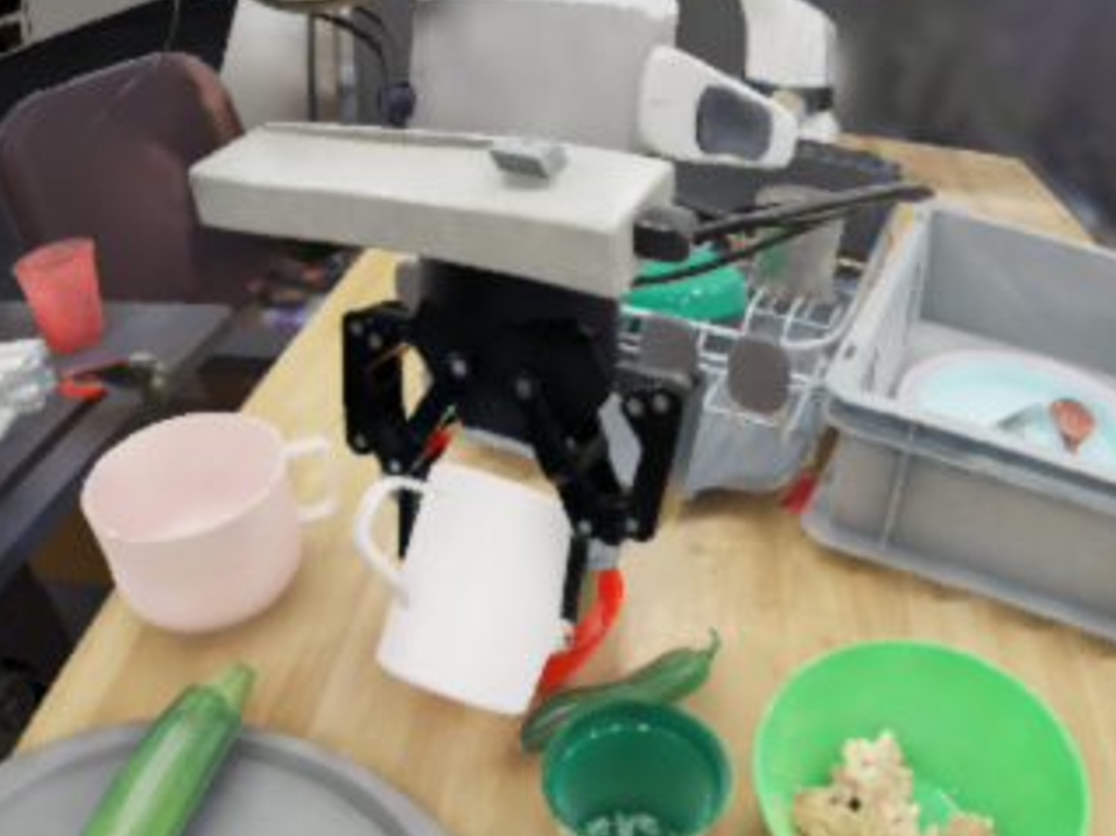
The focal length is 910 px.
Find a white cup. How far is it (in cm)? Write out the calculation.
Location: (467, 578)
Opposite edges: (419, 684), (489, 474)
Size in the image = sqrt((489 - 419)**2 + (684 - 474)**2) = 221 px
Physical size ~ 8.2 cm
Depth = focal length * physical size / size in the image = 910 * 8.2 / 221 = 33.8 cm
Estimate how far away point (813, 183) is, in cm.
75.8
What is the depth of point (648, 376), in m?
0.303
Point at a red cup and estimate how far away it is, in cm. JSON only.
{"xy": [75, 320], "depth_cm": 72.2}
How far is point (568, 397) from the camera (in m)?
0.313
